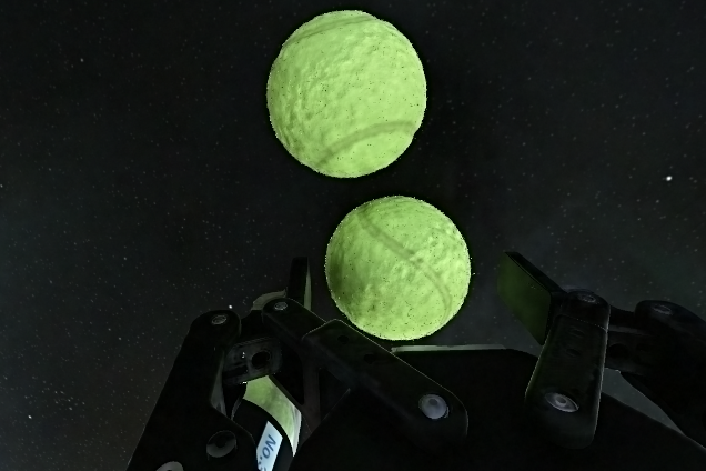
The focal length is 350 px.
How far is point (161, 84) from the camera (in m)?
0.201
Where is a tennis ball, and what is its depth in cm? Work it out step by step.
Pixel: (373, 250)
Opposite edges: (357, 207), (438, 328)
Span in the image = sqrt((438 - 357)^2 + (328 - 207)^2) = 146 px
True span ≈ 6.3 cm
Distance = focal length * true span / span in the image = 350 * 6.3 / 146 = 15.1 cm
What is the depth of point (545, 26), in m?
0.163
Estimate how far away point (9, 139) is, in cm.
22.8
